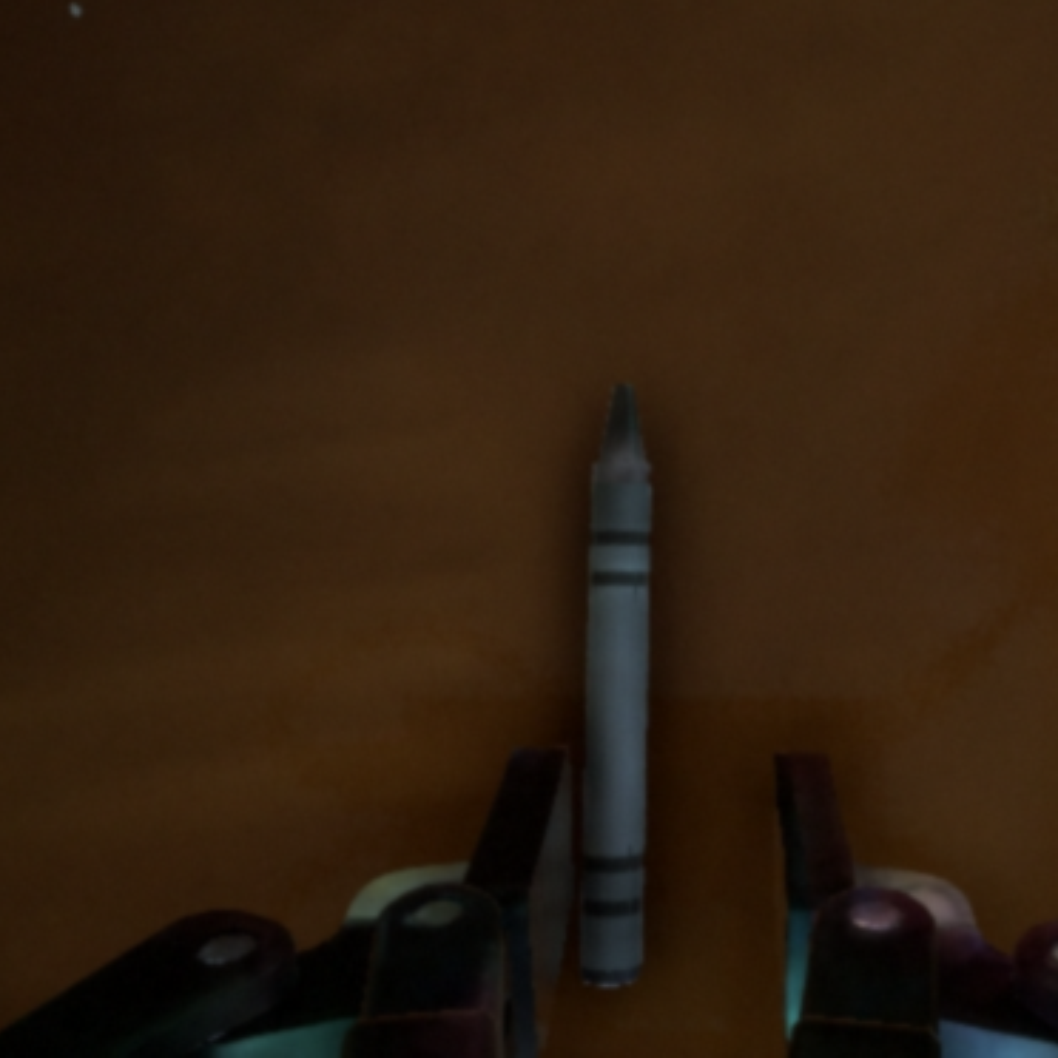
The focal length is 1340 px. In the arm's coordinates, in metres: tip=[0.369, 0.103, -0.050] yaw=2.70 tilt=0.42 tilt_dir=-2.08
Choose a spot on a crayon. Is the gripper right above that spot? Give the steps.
Crayon: at (612, 541)
Spot straight below the gripper: (673, 816)
Error right in the picture ≈ -0.009 m
Error up in the picture ≈ 0.037 m
Picture right, in the arm's axes = (cos(yaw), sin(yaw)) = (cos(2.70), sin(2.70)) = (-0.904, 0.427)
Picture up, in the arm's axes = (-sin(yaw), cos(yaw)) = (-0.427, -0.904)
Move = error right × picture right + error up × picture up = -0.009 × (-0.904, 0.427) + 0.037 × (-0.427, -0.904) = (-0.008, -0.037) m
New position = tip + move = (0.369, 0.103) + (-0.008, -0.037) = (0.361, 0.066) m
Distance to move = √((-0.008)² + (-0.037)²) = 0.038 m
Lined up (within 0.02 m)? 0.038 ≥ 0.02, so no
